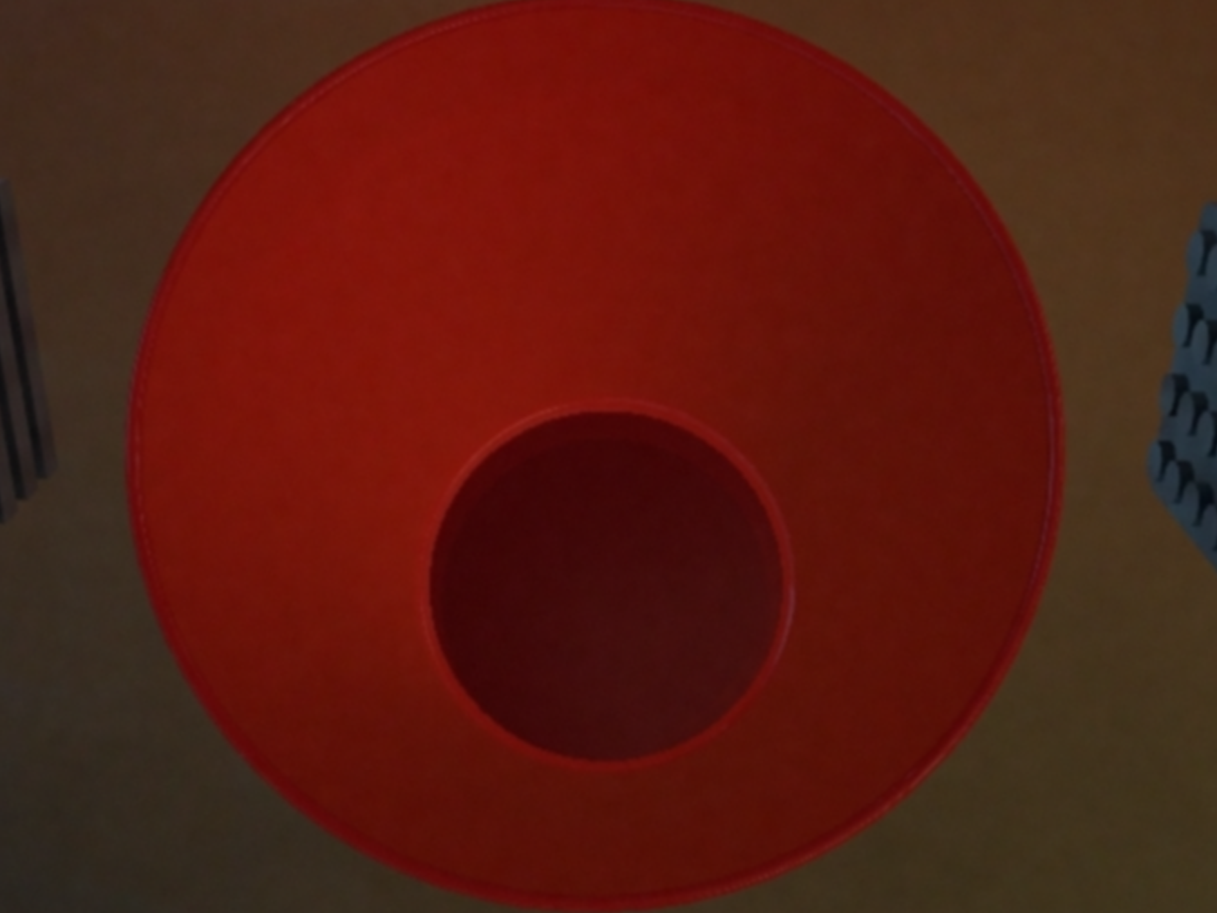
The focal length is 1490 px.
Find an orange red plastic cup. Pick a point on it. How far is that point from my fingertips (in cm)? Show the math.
Where the fingertips would meet: at (603, 294), depth ≈ 12.1 cm
Orange red plastic cup: at (587, 513), depth ≈ 20.3 cm
Ahead = object depth - fingertip depth = 20.3 - 12.1 = 8.2 cm
Right of the fingertips ≈ -0.3 cm
Down from the fingertips ≈ 1.2 cm
Distance = sqrt(ahead^2 + right^2 + down^2) = sqrt(8.2^2 + (-0.3)^2 + 1.2^2) = 8.3 cm
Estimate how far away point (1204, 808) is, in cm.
23.1
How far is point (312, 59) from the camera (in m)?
0.247
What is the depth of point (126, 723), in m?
0.234
